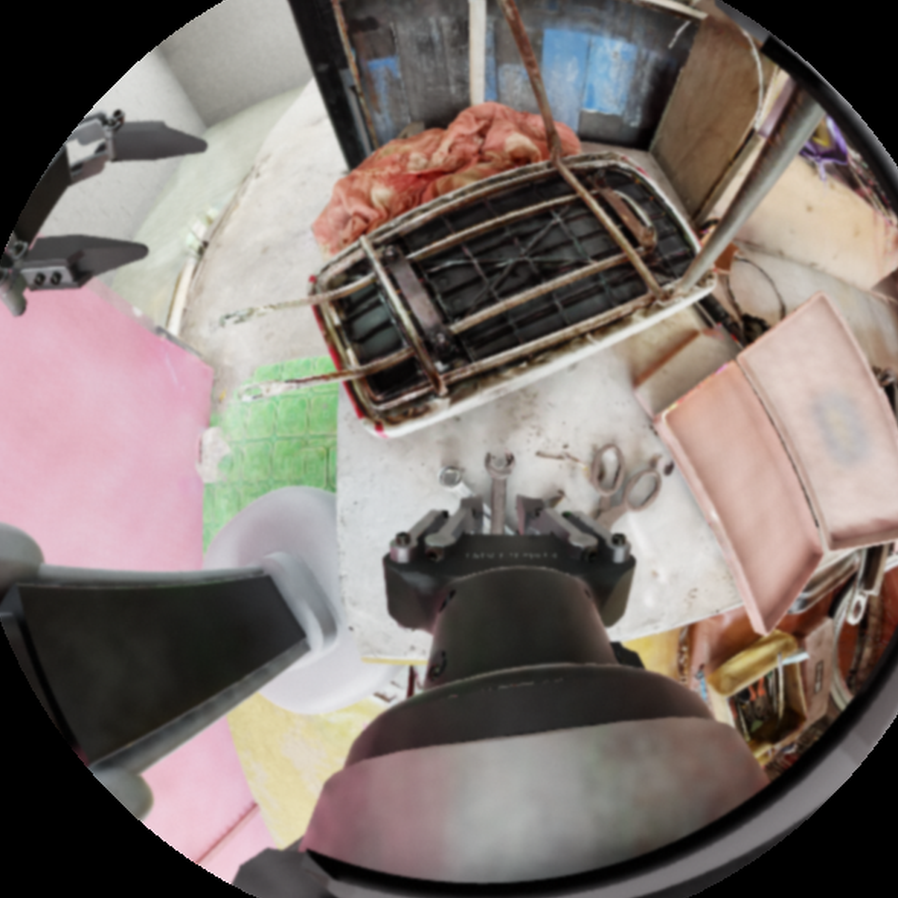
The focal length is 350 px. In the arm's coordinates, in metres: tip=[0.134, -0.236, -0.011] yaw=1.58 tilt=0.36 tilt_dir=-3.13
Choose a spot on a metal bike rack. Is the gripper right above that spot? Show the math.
Metal bike rack: at (481, 273)
Going straight down, the gripper lands at: (497, 496)
Error right in the picture ≈ -0.016 m
Error up in the picture ≈ 0.160 m
Picture right, in the arm's axes = (cos(yaw), sin(yaw)) = (cos(1.58), sin(1.58)) = (-0.009, 1.000)
Picture up, in the arm's axes = (-sin(yaw), cos(yaw)) = (-1.000, -0.009)
Move = error right × picture right + error up × picture up = -0.016 × (-0.009, 1.000) + 0.160 × (-1.000, -0.009) = (-0.160, -0.017) m
Goal = tip + move = (0.134, -0.236) + (-0.160, -0.017) = (-0.026, -0.253) m
Length of the move = √((-0.160)² + (-0.017)²) = 0.161 m
Lined up (within 0.02 m)? 0.161 ≥ 0.02, so no
